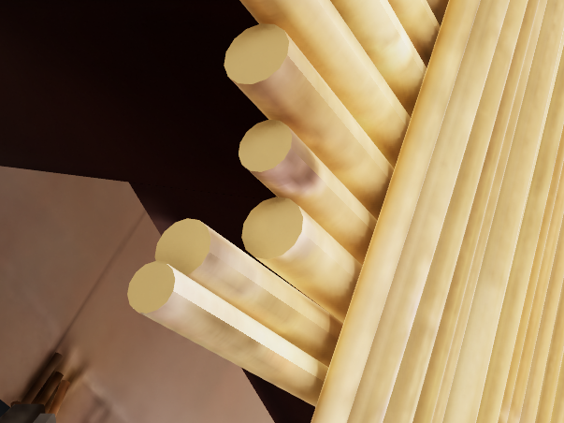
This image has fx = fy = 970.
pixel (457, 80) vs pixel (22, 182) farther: pixel (22, 182)
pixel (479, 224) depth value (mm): 171
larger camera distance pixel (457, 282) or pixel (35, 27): pixel (35, 27)
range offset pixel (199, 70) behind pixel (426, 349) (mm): 65
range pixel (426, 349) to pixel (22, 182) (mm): 577
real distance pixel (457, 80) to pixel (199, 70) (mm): 75
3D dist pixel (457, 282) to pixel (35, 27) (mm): 126
